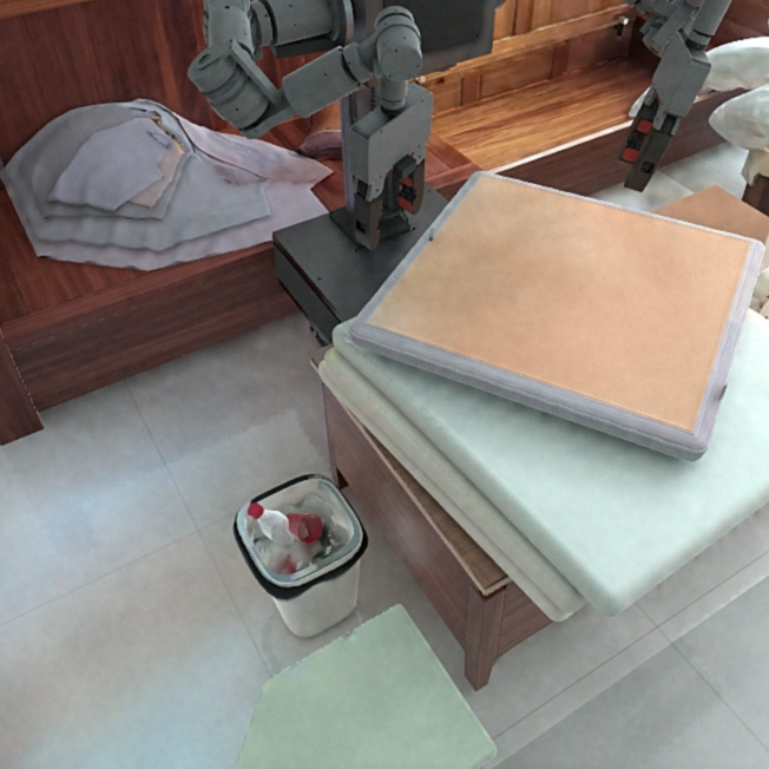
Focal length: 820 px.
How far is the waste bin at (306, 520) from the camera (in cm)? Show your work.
Real size ~ 34.5 cm
Edges: (272, 488), (346, 616)
Size in the image = sqrt((346 - 272)**2 + (616 - 488)**2) = 148 px
Depth = focal length * real size / size in the image = 820 * 34.5 / 148 = 191.1 cm
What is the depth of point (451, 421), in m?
1.510
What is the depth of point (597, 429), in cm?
145.6
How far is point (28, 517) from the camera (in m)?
2.117
